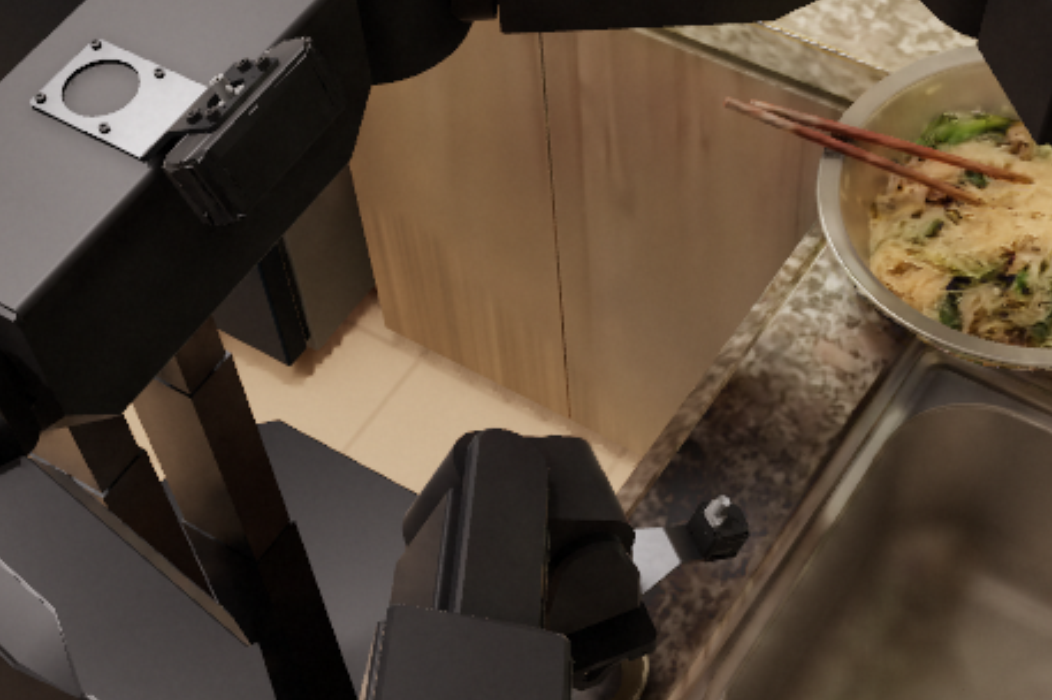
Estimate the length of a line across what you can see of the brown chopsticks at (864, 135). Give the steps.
Actual size ~ 20.3 cm
Edge pixels: (750, 104), (1024, 179)
Size in pixels = sqrt((1024 - 750)**2 + (179 - 104)**2) = 284 px
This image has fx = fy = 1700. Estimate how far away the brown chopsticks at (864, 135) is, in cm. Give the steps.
Depth = focal length * actual size / size in pixels = 1700 * 20.3 / 284 = 121.5 cm
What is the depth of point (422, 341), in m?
2.164
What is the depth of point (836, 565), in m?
1.202
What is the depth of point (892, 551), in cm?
129.6
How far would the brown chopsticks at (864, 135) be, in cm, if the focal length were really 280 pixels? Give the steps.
Depth = focal length * actual size / size in pixels = 280 * 20.3 / 284 = 20.0 cm
